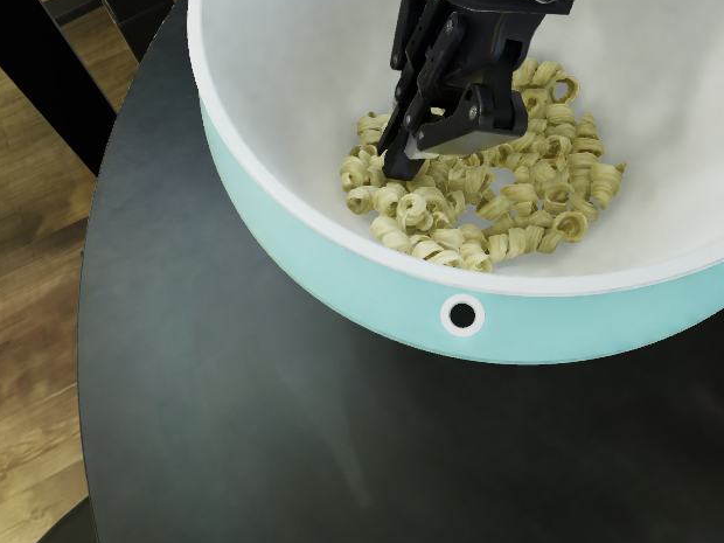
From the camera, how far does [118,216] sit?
1.308ft

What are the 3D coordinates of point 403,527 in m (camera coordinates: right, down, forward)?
(0.023, 0.140, 0.311)

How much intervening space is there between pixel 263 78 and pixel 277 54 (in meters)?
0.026

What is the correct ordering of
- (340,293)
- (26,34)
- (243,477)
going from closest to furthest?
(340,293)
(243,477)
(26,34)

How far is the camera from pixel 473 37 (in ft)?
0.869

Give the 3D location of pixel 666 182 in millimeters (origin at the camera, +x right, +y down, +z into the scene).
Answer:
(165, -48, 316)

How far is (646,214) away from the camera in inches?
12.28

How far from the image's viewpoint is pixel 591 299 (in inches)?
7.48

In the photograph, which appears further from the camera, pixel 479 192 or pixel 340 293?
pixel 479 192

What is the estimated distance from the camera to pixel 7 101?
1.442 metres

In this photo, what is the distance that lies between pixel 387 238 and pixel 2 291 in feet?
3.961

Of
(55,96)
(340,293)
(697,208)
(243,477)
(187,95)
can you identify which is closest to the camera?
(340,293)

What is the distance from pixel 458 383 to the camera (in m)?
0.339

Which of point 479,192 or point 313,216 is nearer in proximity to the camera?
point 313,216

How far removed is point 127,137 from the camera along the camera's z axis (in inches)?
16.73

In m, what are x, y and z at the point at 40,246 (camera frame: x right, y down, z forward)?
(-0.720, -0.055, 1.272)

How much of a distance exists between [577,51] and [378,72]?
130mm

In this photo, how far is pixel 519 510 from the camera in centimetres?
31.0

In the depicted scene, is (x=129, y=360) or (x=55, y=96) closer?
(x=129, y=360)

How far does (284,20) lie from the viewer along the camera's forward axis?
0.320 metres

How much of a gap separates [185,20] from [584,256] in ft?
1.181

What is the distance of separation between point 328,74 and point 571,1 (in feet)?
0.678
